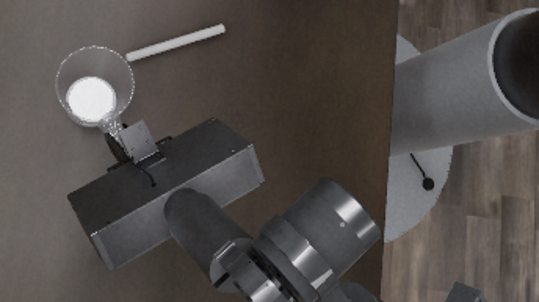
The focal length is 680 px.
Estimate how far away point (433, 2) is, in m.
1.904
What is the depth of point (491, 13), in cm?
194.2
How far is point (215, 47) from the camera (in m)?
0.902
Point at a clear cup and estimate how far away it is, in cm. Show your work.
Position in the image: (93, 69)
Endpoints: (88, 126), (100, 47)
Apparent span = √((100 − 88)² + (126 − 47)²) = 80 px
True span ≈ 9.1 cm
Distance = focal length × true span ÷ apparent span = 680 × 9.1 ÷ 80 = 77.3 cm
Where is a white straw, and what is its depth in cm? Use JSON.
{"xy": [193, 35], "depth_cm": 88.6}
